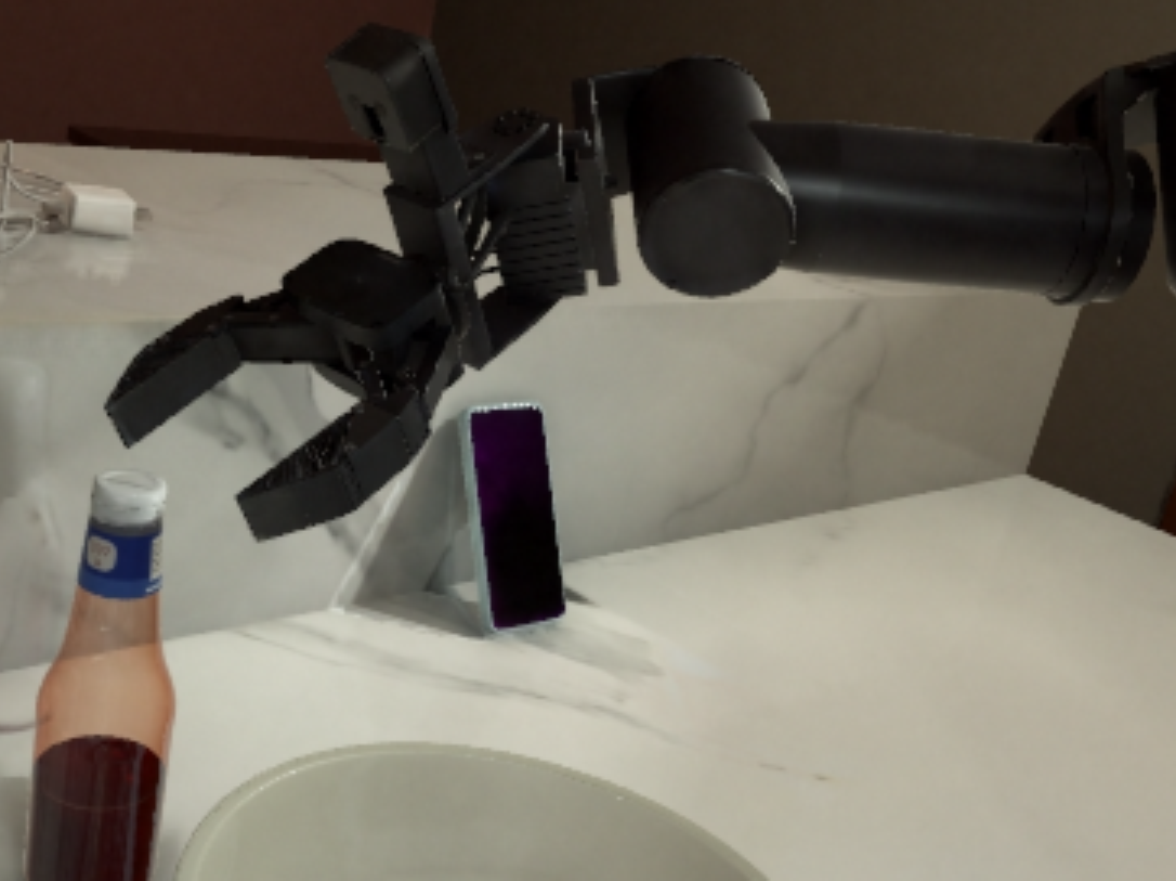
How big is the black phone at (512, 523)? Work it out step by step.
Actual span ≈ 16.0 cm
Edge pixels: (499, 403), (525, 630)
Apparent span = √((525 − 499)² + (630 − 403)²) = 228 px
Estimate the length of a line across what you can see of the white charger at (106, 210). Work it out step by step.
Actual span ≈ 7.7 cm
Edge pixels: (39, 205), (152, 214)
Apparent span = √((152 − 39)² + (214 − 205)²) = 113 px
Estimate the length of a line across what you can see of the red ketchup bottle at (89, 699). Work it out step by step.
Actual span ≈ 6.0 cm
Edge pixels: (36, 695), (174, 706)
Apparent span = √((174 − 36)² + (706 − 695)²) = 138 px
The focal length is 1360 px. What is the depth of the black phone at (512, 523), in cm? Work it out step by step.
Depth = focal length × actual span ÷ apparent span = 1360 × 16.0 ÷ 228 = 95.4 cm
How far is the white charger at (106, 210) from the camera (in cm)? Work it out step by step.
Depth = focal length × actual span ÷ apparent span = 1360 × 7.7 ÷ 113 = 92.7 cm
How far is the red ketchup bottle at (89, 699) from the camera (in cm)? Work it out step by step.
Depth = focal length × actual span ÷ apparent span = 1360 × 6.0 ÷ 138 = 59.1 cm
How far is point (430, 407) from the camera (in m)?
0.599
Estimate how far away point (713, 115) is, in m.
0.665
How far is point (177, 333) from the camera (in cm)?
66.7
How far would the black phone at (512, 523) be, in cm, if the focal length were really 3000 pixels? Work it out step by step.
Depth = focal length × actual span ÷ apparent span = 3000 × 16.0 ÷ 228 = 210.5 cm
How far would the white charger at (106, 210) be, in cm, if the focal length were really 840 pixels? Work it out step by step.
Depth = focal length × actual span ÷ apparent span = 840 × 7.7 ÷ 113 = 57.2 cm
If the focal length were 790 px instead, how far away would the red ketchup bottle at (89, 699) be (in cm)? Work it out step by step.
Depth = focal length × actual span ÷ apparent span = 790 × 6.0 ÷ 138 = 34.3 cm
